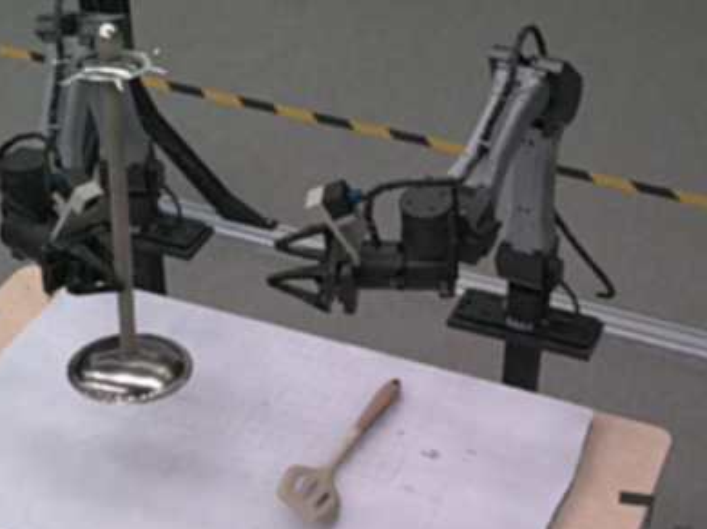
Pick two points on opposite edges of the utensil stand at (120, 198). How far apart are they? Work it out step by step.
True size ≈ 44.7 cm
Opposite edges: (111, 23), (131, 403)
Size in the image = √((131 - 111)² + (403 - 23)²) = 381 px
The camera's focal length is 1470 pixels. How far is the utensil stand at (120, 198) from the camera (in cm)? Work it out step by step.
Distance from the camera = focal length × true size / size in the image = 1470 × 44.7 / 381 = 172.5 cm
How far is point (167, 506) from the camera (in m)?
1.800
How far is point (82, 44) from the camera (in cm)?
185.7
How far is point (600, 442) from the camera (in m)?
1.938
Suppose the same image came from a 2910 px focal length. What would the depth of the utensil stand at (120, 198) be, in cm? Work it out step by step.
Distance from the camera = focal length × true size / size in the image = 2910 × 44.7 / 381 = 341.4 cm
